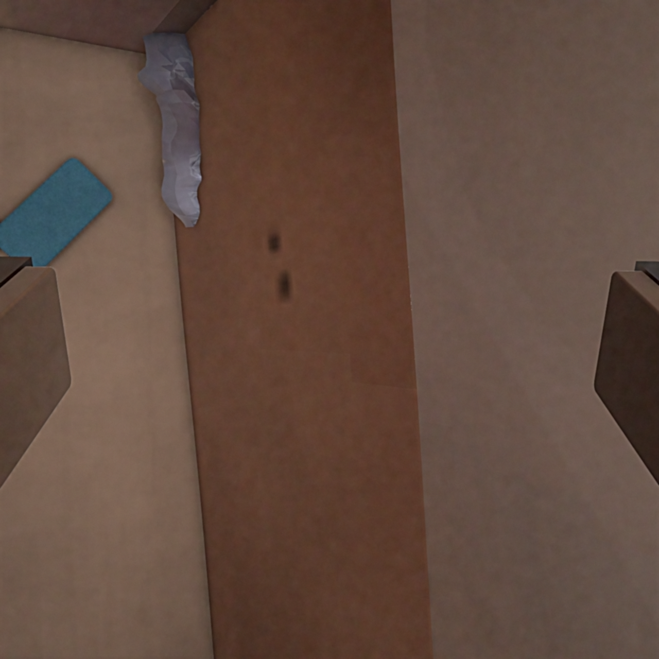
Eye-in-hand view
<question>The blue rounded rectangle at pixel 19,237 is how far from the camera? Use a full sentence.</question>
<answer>The camera sees the blue rounded rectangle at pixel 19,237 at a depth of 74.0cm.</answer>
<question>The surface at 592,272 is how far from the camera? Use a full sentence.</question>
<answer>The camera sees the surface at 592,272 at a depth of 34.6cm.</answer>
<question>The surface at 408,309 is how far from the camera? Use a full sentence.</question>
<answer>The camera sees the surface at 408,309 at a depth of 48.7cm.</answer>
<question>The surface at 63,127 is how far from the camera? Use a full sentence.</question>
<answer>The camera sees the surface at 63,127 at a depth of 76.7cm.</answer>
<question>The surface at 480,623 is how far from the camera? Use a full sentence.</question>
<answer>The camera sees the surface at 480,623 at a depth of 44.4cm.</answer>
